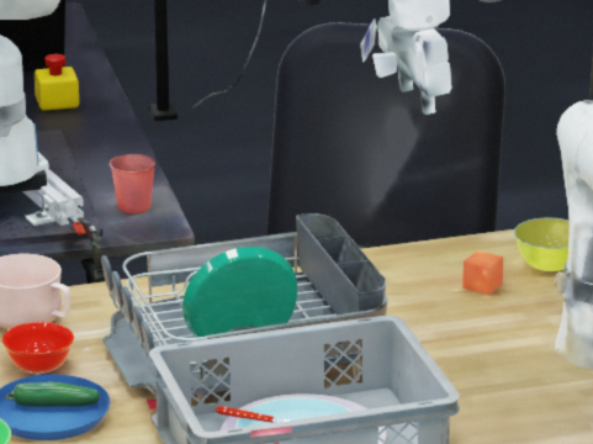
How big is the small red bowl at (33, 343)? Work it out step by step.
True size ≈ 9.8 cm
Edge pixels: (6, 347), (70, 347)
Apparent size = 70 - 6 = 64 px
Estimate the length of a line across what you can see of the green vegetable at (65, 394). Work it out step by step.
True size ≈ 14.1 cm
Edge pixels: (6, 394), (99, 394)
Apparent size = 99 - 6 = 93 px
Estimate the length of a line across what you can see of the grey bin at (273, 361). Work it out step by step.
True size ≈ 46.1 cm
Edge pixels: (156, 429), (455, 388)
Apparent size = √((455 - 156)² + (429 - 388)²) = 302 px
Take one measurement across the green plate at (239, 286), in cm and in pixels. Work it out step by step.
True size ≈ 17.7 cm
Edge pixels: (183, 298), (297, 279)
Apparent size = √((297 - 183)² + (298 - 279)²) = 116 px
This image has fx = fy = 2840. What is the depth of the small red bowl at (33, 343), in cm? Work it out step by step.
Distance from the camera = focal length · true size / apparent size = 2840 · 9.8 / 64 = 434.9 cm
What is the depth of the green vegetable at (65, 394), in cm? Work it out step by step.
Distance from the camera = focal length · true size / apparent size = 2840 · 14.1 / 93 = 430.6 cm
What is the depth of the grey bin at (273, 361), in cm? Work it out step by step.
Distance from the camera = focal length · true size / apparent size = 2840 · 46.1 / 302 = 433.5 cm
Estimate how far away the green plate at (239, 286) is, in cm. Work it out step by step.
Distance from the camera = focal length · true size / apparent size = 2840 · 17.7 / 116 = 433.3 cm
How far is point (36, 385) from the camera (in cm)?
429.3
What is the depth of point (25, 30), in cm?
541.8
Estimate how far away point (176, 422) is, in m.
4.164
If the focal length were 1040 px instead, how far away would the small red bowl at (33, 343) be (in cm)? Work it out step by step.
Distance from the camera = focal length · true size / apparent size = 1040 · 9.8 / 64 = 159.2 cm
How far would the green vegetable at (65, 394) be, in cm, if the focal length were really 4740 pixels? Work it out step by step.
Distance from the camera = focal length · true size / apparent size = 4740 · 14.1 / 93 = 718.6 cm
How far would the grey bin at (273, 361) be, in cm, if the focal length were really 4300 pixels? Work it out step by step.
Distance from the camera = focal length · true size / apparent size = 4300 · 46.1 / 302 = 656.4 cm
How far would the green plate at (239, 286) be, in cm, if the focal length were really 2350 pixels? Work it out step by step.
Distance from the camera = focal length · true size / apparent size = 2350 · 17.7 / 116 = 358.6 cm
